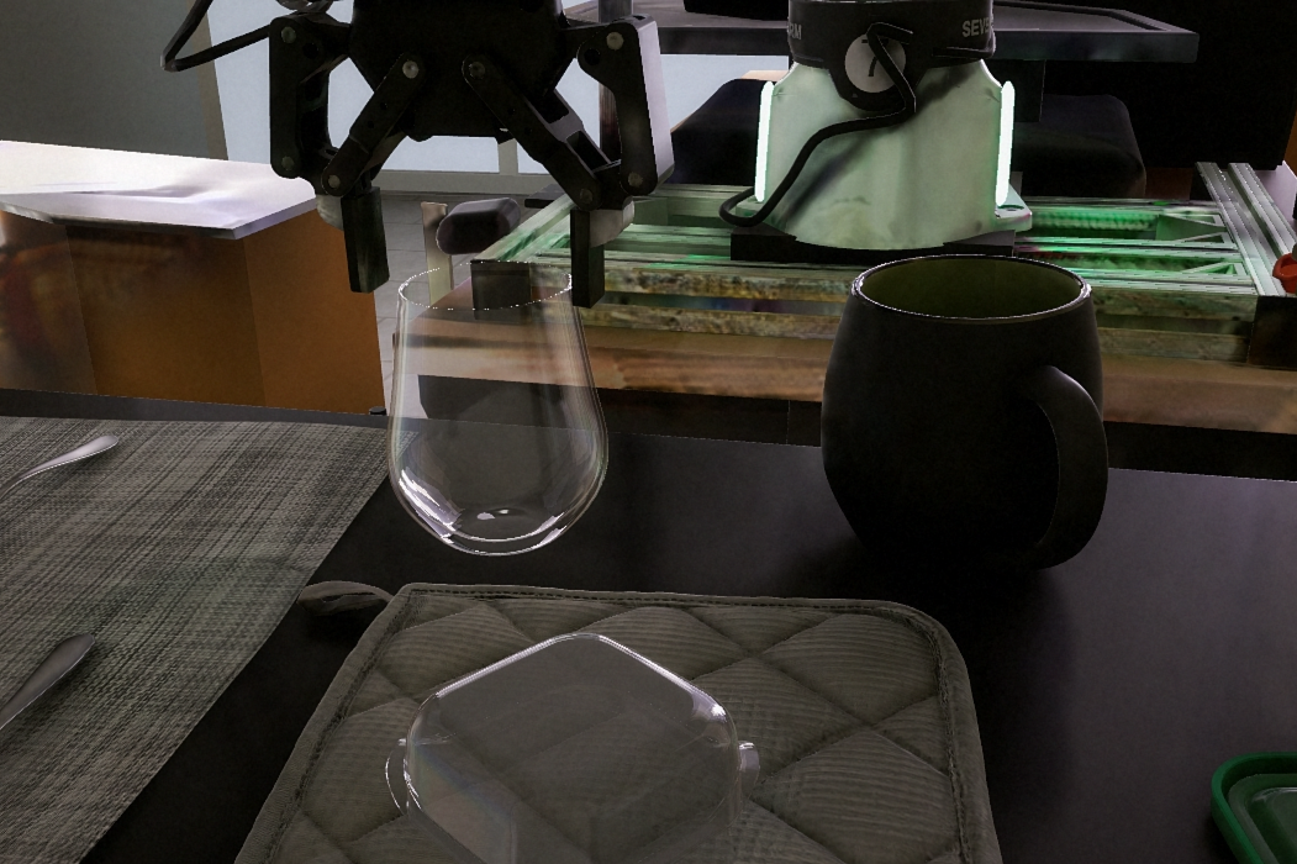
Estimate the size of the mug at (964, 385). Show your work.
Actual size: about 13.3 cm
Edges: (964, 254), (964, 582)
Size in pixels = 582 - 254 = 328 px
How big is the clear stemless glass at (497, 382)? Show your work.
Actual size: about 12.2 cm
Edges: (497, 261), (497, 555)
Size in pixels = 555 - 261 = 294 px
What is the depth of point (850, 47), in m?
0.795
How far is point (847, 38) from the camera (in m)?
0.795
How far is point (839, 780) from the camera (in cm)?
40.1
